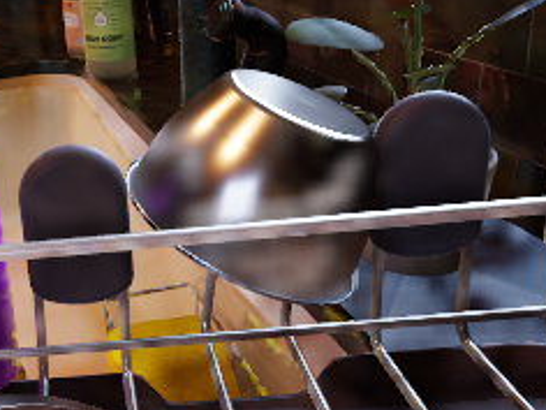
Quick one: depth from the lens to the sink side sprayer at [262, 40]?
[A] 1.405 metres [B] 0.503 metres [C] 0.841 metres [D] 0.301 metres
[B]
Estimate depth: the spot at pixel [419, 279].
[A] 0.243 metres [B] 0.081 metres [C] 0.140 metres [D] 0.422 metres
[D]
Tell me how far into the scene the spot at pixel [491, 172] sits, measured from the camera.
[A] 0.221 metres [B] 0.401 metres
[B]
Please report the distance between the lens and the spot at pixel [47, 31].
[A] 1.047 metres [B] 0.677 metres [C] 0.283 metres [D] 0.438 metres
[A]
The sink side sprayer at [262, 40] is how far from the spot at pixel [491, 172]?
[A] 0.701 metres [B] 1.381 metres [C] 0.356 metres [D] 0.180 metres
[D]
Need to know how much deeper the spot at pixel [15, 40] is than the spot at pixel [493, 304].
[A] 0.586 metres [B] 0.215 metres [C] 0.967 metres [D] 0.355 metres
[A]
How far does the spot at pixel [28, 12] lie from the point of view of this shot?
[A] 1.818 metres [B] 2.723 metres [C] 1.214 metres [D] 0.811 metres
[C]
